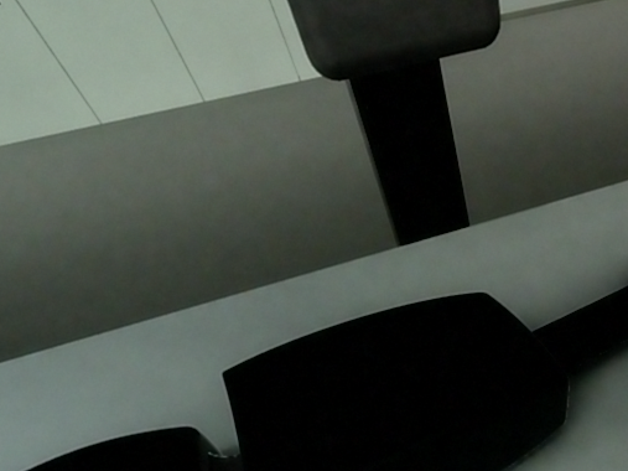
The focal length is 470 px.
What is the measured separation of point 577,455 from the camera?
98 mm

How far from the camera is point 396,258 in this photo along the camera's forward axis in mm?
201

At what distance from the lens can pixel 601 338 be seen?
0.376 ft

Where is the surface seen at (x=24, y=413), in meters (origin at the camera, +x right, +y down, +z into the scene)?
(-0.087, 0.063, 0.198)

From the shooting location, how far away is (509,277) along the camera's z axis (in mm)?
165

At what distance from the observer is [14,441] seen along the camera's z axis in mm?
187

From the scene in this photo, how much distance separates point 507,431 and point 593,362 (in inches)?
1.88

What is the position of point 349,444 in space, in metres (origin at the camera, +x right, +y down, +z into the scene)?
(0.008, 0.042, 0.093)

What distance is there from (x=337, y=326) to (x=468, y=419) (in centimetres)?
4.7

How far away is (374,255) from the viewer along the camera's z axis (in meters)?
0.208

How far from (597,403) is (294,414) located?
79 mm

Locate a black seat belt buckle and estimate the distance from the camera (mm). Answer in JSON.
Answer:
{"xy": [440, 405], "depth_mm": 94}

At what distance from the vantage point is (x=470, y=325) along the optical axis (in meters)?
0.116

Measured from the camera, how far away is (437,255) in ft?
0.632
